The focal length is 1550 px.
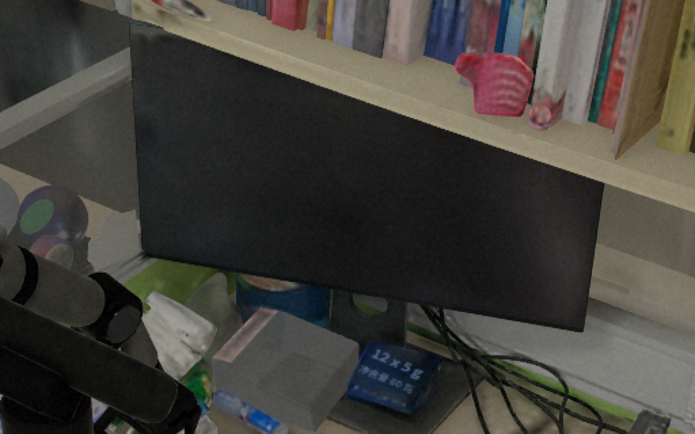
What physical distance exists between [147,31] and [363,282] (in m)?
0.403

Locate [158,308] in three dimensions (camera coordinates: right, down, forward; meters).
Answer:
(-0.238, 0.115, 1.944)

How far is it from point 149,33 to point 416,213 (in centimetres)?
37.4

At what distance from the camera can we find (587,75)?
1.537 meters

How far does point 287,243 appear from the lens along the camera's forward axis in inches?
74.50

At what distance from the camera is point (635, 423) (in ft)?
5.990

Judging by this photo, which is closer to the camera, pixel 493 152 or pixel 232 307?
pixel 493 152

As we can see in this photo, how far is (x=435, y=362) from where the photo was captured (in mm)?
1942

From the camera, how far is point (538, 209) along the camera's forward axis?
5.824 feet

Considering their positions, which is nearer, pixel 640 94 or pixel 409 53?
pixel 640 94

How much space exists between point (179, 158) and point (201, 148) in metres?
0.034

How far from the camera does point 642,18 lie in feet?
4.704

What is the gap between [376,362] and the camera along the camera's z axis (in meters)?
1.958

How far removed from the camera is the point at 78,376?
0.977 m

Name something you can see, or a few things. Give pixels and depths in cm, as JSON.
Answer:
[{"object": "shelved book", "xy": [372, 25], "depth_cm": 166.9}, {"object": "translucent grey plastic box", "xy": [269, 350], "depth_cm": 196.3}, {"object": "small blue packet", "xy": [403, 389], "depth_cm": 192.3}]

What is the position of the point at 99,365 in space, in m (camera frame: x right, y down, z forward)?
(-0.156, 0.094, 0.973)

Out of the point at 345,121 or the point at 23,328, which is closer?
the point at 23,328

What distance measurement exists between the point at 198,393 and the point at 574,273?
493 millimetres
